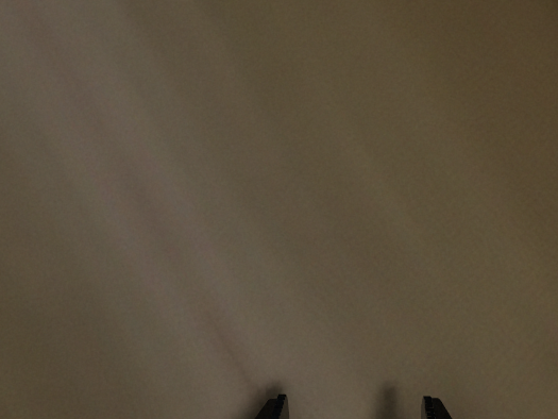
What is the depth value of point (418, 391)? Use a full sentence.
The z-distance from the camera to point (418, 391) is 0.115 meters.
How far does point (237, 398) lie from the point of view of this shot? Use a full sentence.
Point (237, 398) appears at a camera distance of 0.119 meters.
depth from camera for point (189, 70)
Use a full sentence.
Along the camera's viewing axis, point (189, 70) is 0.134 meters out.
What's the distance from my viewpoint to point (299, 321)? Use a full sentence.
Along the camera's viewing axis, point (299, 321) is 0.121 meters out.
Estimate the distance between the camera and point (552, 258). Use a full sentence.
Point (552, 258) has a depth from the camera of 0.117 meters.
Estimate how far from the lens point (419, 167) is. Use a full sentence.
The camera sees point (419, 167) at a depth of 0.124 meters.
Compute the depth of point (259, 102) in camera coordinates. Use a full sentence.
From where the picture was taken, point (259, 102) is about 0.131 meters away.
Give an estimate of the distance between point (237, 398) and point (189, 70). Use a full sentence.
A straight line from point (237, 398) to point (189, 70) would be 0.064 meters long.
